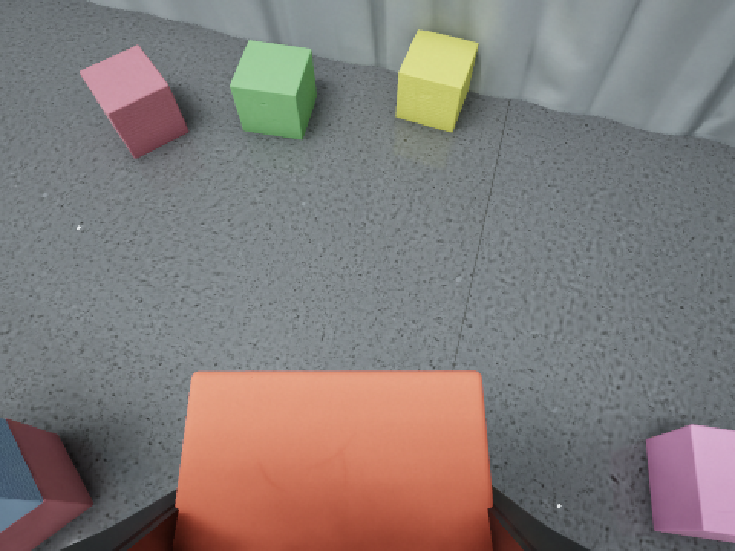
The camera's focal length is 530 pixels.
### Pick the nearer of point <287, 415> and the red block seen at <143, 94>.
Point <287, 415>.

### How far away does the yellow block seen at <431, 92> sit from the point where this was shot in mm?
428 millimetres.

### how far away is the green block seen at <264, 71> from the camera in this shot
I need it in mm.
421 millimetres.

### What is the distance between the camera and point <585, 46> in mm?
408 millimetres.

